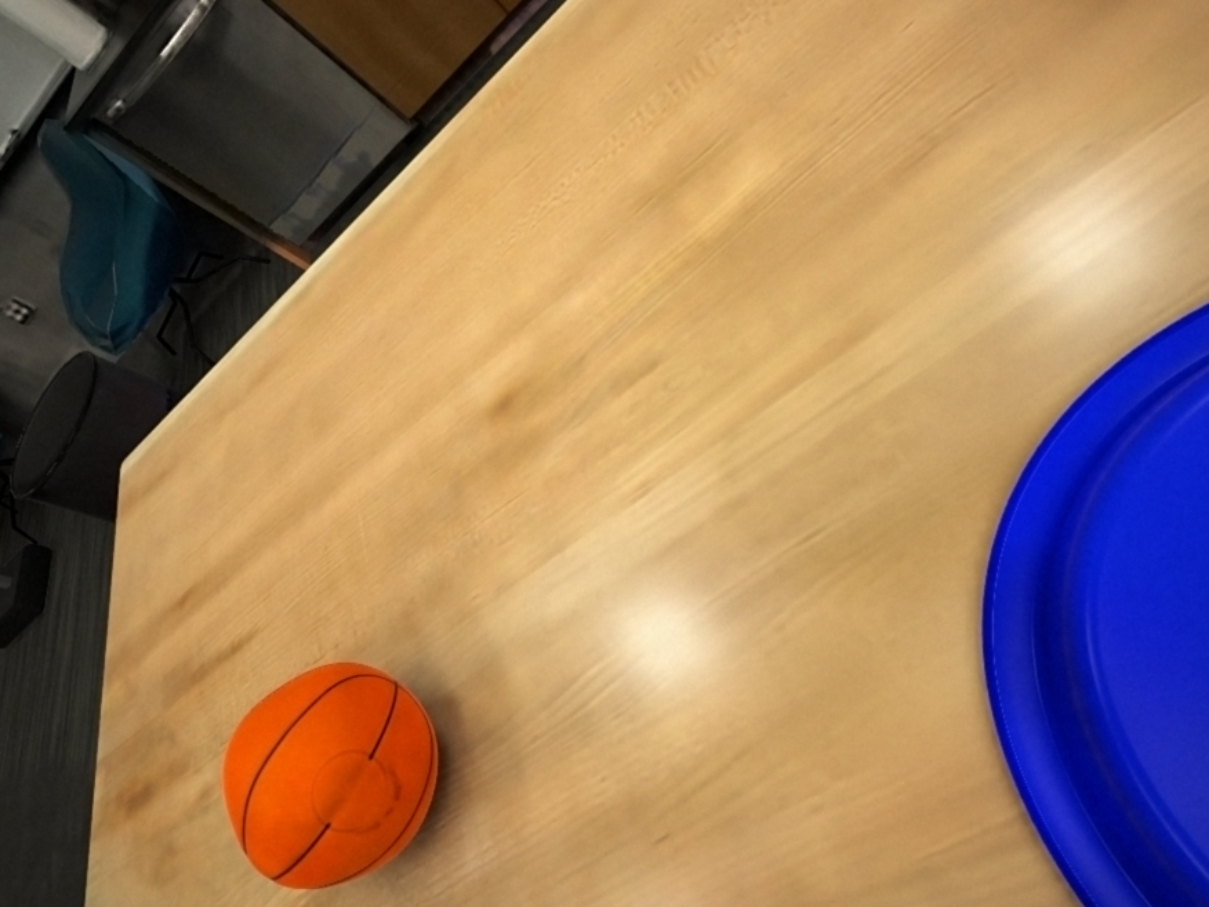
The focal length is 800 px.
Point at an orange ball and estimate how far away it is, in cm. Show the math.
Location: (348, 747)
Edges: (285, 683), (377, 868)
Size in the image = sqrt((377 - 285)^2 + (868 - 683)^2) = 207 px
True size ≈ 8.1 cm
Depth = focal length * true size / size in the image = 800 * 8.1 / 207 = 31.3 cm
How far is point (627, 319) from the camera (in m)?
0.387
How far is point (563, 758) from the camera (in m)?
0.319
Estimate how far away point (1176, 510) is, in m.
0.203
